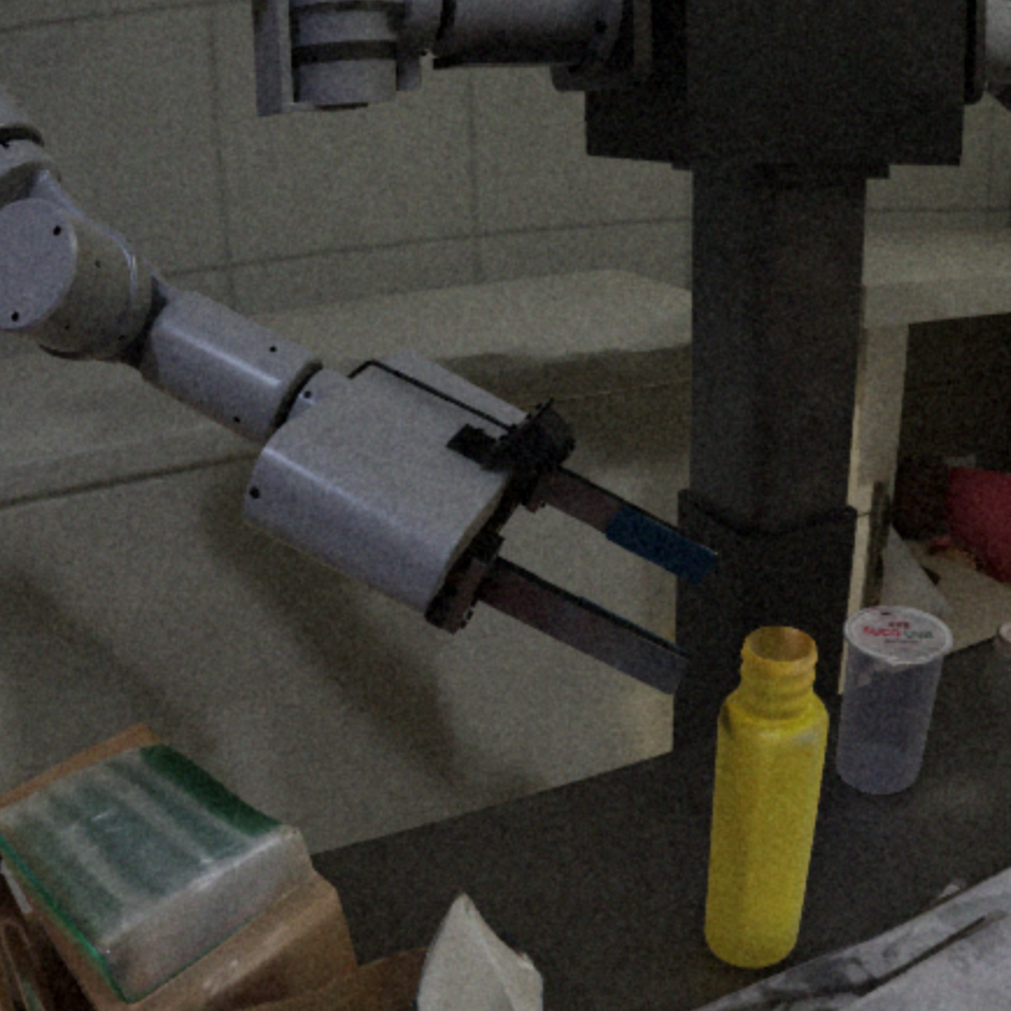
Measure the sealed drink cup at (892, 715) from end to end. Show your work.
Physical span ≈ 13.3 cm
Endpoints: (888, 794), (899, 605)
Span in the image = √((899 − 888)² + (794 − 605)²) = 189 px
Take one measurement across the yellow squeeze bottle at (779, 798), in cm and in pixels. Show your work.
Physical span ≈ 5.2 cm
Endpoints: (715, 791), (817, 803)
Span in the image = √((817 − 715)² + (803 − 791)²) = 103 px
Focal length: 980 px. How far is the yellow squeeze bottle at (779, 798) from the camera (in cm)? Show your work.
Distance from the camera = focal length × physical span ÷ span in the image = 980 × 5.2 ÷ 103 = 49.5 cm
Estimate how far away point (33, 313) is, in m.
0.356
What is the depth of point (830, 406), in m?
0.895
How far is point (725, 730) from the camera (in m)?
0.461
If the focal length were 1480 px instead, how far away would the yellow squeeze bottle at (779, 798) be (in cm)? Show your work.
Distance from the camera = focal length × physical span ÷ span in the image = 1480 × 5.2 ÷ 103 = 74.7 cm
